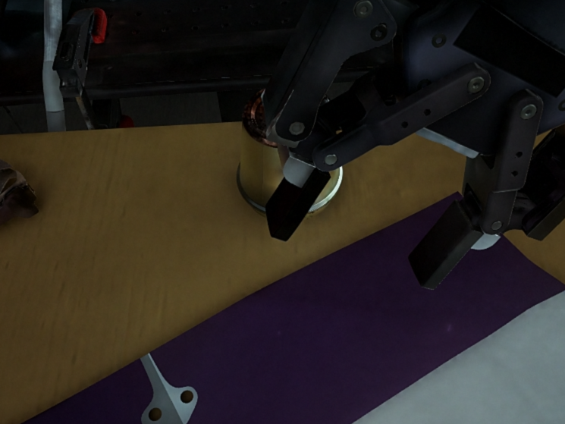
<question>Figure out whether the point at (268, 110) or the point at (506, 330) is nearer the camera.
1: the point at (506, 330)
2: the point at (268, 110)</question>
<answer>2</answer>
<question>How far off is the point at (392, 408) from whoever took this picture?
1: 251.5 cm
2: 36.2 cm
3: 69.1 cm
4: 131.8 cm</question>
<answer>2</answer>
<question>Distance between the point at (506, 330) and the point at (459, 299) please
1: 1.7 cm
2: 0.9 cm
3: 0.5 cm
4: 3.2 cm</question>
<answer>4</answer>
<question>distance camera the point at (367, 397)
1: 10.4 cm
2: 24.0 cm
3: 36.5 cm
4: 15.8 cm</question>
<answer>3</answer>
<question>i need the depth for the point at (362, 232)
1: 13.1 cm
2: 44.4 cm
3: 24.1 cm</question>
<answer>2</answer>
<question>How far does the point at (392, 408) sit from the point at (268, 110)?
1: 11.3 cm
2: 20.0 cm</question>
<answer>2</answer>
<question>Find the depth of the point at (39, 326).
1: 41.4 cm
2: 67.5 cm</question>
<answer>1</answer>
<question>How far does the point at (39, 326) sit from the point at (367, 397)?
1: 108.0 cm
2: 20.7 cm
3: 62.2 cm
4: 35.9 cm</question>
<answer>2</answer>
